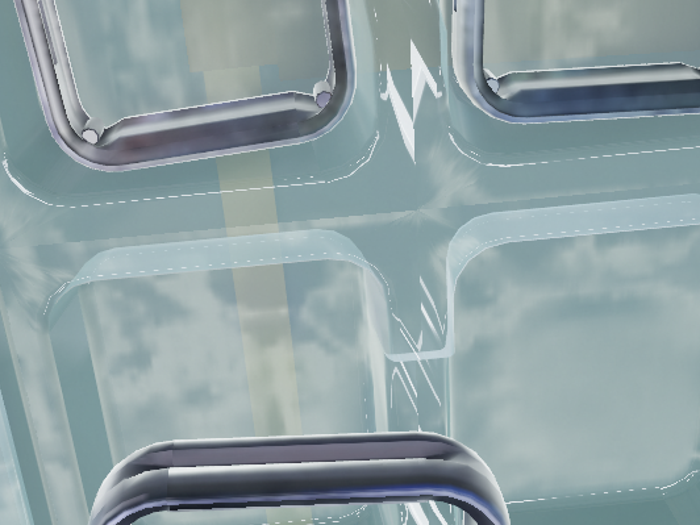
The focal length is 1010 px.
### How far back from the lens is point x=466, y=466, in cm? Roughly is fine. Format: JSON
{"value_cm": 10}

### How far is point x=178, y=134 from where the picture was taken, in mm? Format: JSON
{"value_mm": 137}

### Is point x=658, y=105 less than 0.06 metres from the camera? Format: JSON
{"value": false}

